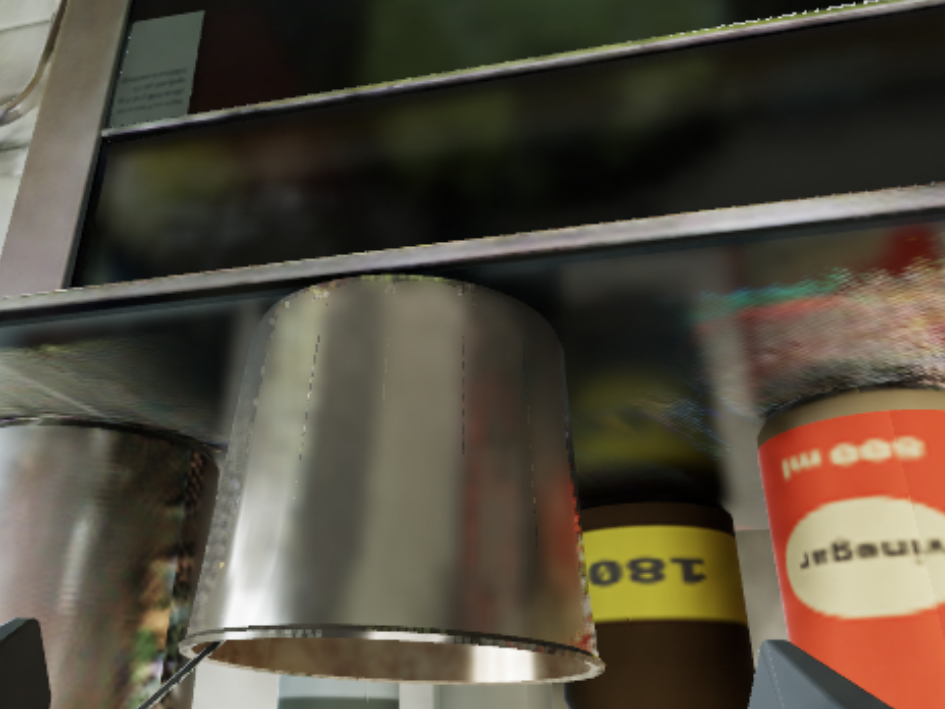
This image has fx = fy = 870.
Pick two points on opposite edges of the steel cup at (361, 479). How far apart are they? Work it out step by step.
True span ~ 6.5 cm
Opposite edges: (222, 479), (576, 479)
Span in the image = 576 - 222 = 354 px
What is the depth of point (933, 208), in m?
0.148
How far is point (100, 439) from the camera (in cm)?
24.2
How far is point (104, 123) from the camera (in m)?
0.420
